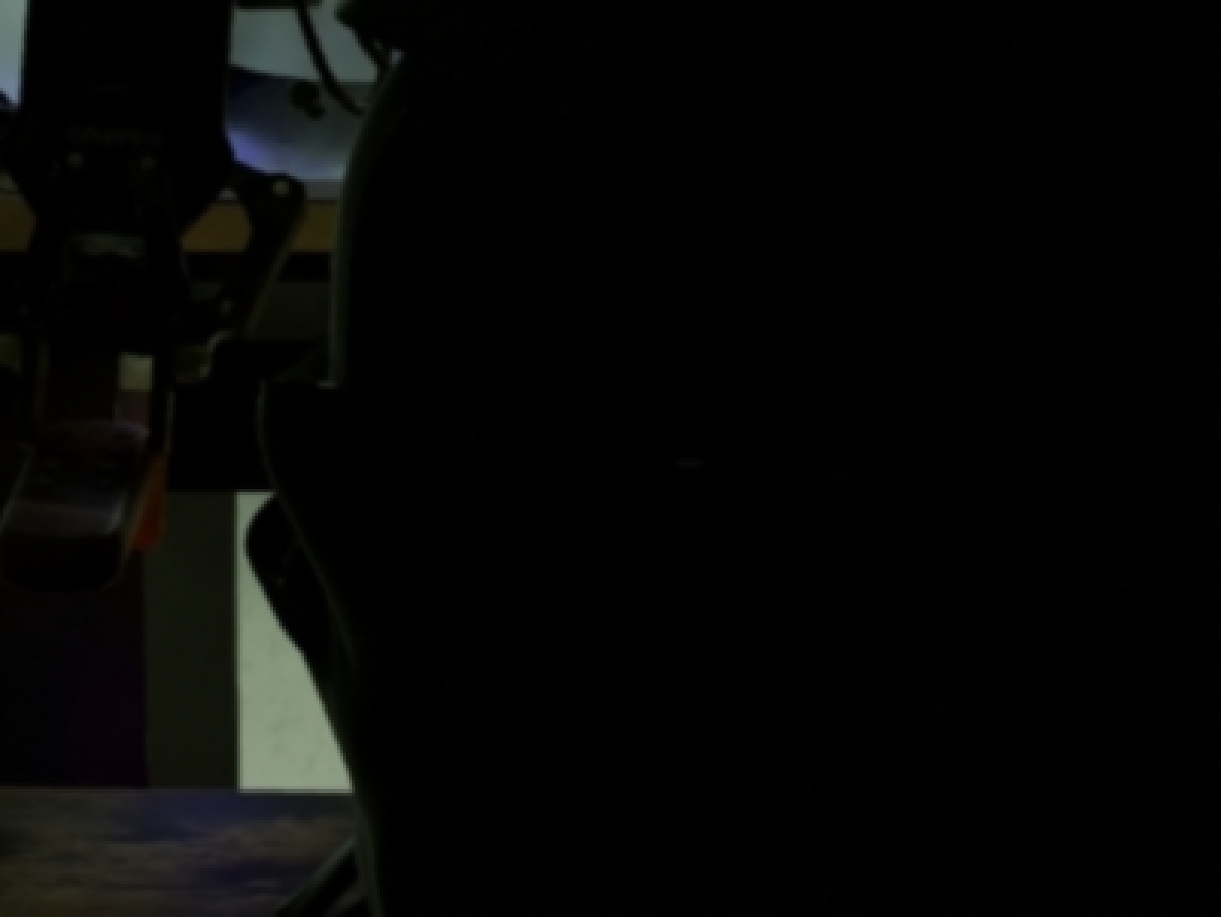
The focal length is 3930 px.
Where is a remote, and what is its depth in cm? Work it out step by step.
Location: (92, 499)
Endpoints: (15, 487), (136, 527)
Apparent span = √((136 - 15)² + (527 - 487)²) = 127 px
True span ≈ 4.5 cm
Depth = focal length × true span / apparent span = 3930 × 4.5 / 127 = 139.3 cm
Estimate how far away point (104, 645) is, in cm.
175.6
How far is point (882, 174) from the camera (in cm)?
97.6
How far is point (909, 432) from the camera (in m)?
0.982
